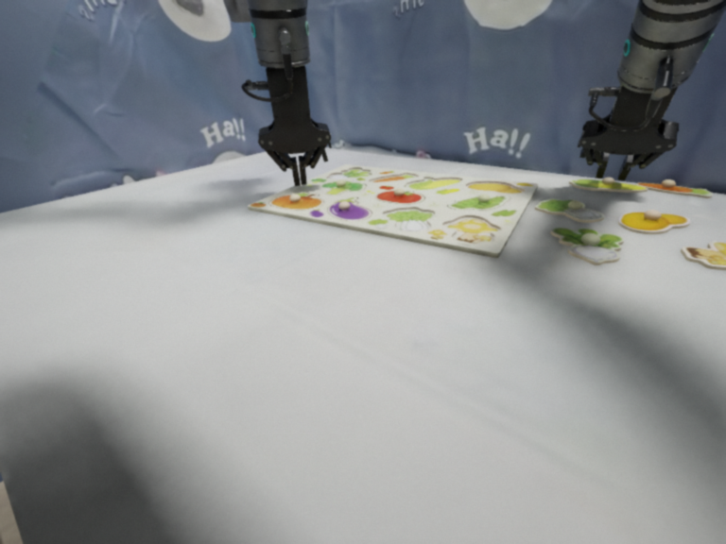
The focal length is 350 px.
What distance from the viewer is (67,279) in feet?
0.99

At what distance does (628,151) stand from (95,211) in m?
0.65

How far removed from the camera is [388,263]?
11.85 inches

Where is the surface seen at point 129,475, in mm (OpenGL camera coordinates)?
(-99, -86, -150)

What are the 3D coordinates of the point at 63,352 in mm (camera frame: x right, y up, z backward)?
(-186, -50, -220)

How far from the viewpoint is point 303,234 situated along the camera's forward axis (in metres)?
0.36

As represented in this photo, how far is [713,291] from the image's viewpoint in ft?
0.81

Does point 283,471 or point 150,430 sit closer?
point 283,471

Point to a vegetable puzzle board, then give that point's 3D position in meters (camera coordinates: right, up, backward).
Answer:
(501, 225), at (0.136, 0.046, -0.348)

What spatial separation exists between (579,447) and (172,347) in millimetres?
224

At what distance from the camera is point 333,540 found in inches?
4.96

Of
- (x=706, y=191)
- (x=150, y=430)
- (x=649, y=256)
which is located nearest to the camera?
(x=150, y=430)

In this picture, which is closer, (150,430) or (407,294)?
(150,430)

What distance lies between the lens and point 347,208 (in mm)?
400

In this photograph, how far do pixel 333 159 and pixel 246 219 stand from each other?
0.31 m

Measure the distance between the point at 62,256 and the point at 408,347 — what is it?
0.35 meters

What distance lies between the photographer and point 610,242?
0.31 metres

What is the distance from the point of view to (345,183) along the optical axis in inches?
18.93
